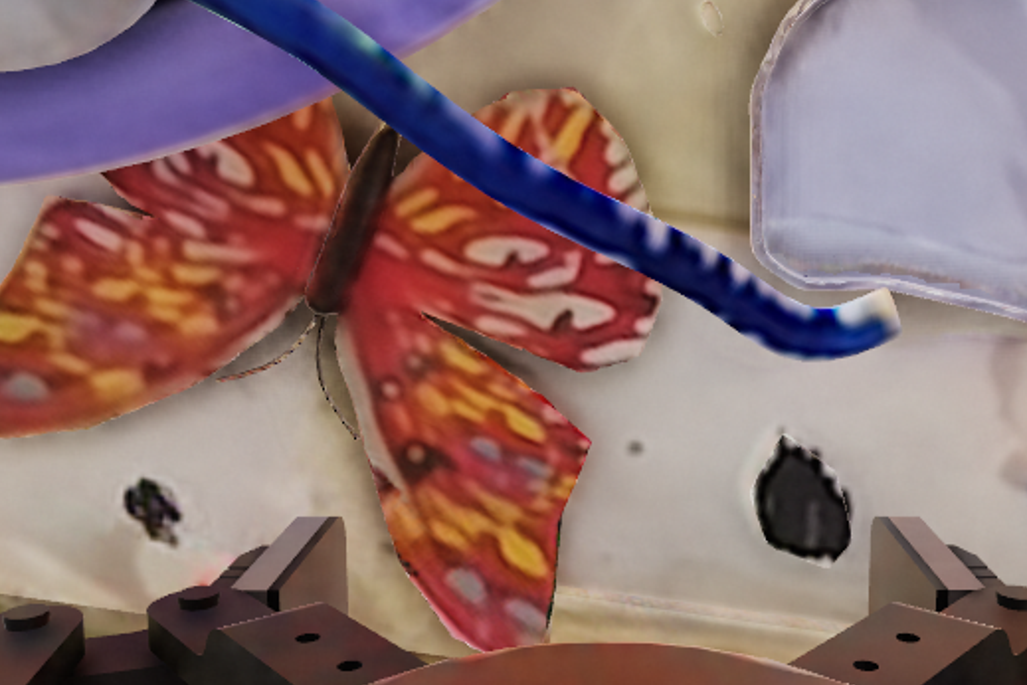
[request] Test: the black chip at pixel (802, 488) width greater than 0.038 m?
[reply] no
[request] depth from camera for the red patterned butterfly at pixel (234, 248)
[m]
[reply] 0.260 m
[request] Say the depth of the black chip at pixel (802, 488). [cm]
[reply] 26.2 cm
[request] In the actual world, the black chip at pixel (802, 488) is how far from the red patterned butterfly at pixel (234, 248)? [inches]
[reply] 5.5 in
